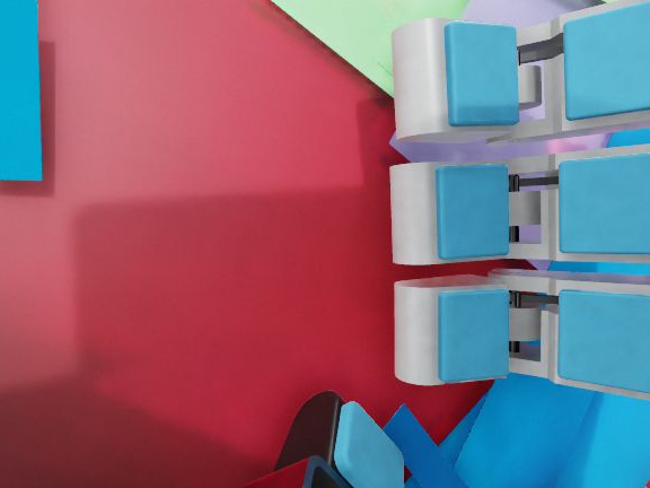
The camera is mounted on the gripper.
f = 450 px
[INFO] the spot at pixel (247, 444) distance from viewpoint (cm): 11.2
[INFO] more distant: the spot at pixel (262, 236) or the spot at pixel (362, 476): spot at pixel (262, 236)
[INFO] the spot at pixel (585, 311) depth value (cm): 10.8
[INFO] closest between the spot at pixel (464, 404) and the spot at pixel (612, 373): spot at pixel (612, 373)
